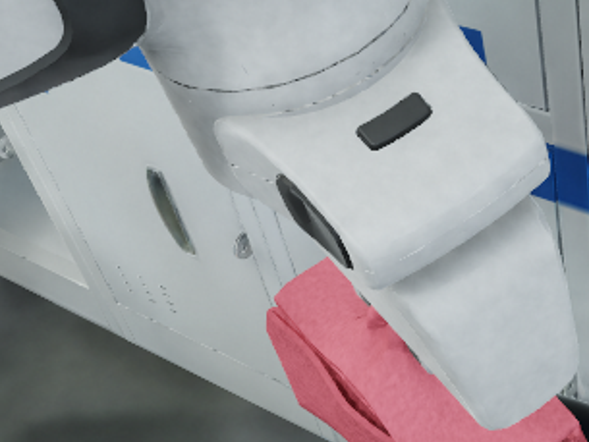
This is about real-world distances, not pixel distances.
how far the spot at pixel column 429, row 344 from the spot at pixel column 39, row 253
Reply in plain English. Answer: The spot at pixel column 429, row 344 and the spot at pixel column 39, row 253 sit about 122.3 centimeters from each other.
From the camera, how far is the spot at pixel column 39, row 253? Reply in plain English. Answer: From where the picture was taken, the spot at pixel column 39, row 253 is about 148.9 centimeters away.
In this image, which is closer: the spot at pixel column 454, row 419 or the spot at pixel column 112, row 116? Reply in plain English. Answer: Comparing how far the spot at pixel column 454, row 419 and the spot at pixel column 112, row 116 are from the camera, the nearer is the spot at pixel column 454, row 419.
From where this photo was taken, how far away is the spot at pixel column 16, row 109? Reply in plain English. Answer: From the lens, the spot at pixel column 16, row 109 is about 119.8 centimeters away.
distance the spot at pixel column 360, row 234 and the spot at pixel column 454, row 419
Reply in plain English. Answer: In the real scene, the spot at pixel column 360, row 234 and the spot at pixel column 454, row 419 are separated by 16.2 centimeters, point to point.
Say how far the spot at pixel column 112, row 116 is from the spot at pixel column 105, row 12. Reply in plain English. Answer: The real-world distance between the spot at pixel column 112, row 116 and the spot at pixel column 105, row 12 is approximately 79.3 centimeters.
